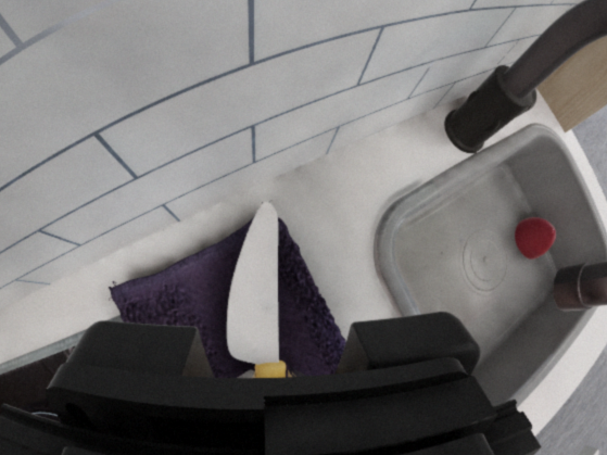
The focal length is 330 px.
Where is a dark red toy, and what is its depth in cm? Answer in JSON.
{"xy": [541, 235], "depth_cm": 23.2}
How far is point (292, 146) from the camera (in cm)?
16.4
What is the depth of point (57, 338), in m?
0.160
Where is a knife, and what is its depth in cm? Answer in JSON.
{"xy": [249, 330], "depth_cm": 14.3}
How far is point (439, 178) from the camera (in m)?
0.200
